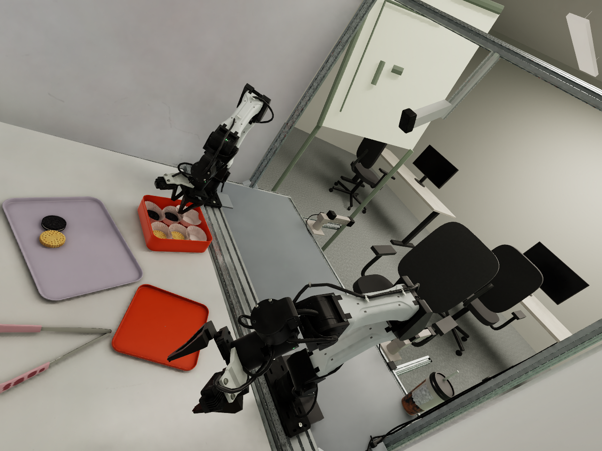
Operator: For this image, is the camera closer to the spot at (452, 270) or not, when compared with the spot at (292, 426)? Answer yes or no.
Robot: no
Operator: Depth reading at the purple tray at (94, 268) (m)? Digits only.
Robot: 0.776
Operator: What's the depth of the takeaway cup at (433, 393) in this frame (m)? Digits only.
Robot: 0.999
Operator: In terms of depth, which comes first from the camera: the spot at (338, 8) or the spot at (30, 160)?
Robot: spot at (30, 160)
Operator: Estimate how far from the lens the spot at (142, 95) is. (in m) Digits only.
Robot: 1.082
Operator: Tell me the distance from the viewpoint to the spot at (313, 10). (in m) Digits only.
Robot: 1.115
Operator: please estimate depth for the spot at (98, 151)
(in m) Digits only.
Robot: 1.088
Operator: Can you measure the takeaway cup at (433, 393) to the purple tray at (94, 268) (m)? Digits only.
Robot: 1.039
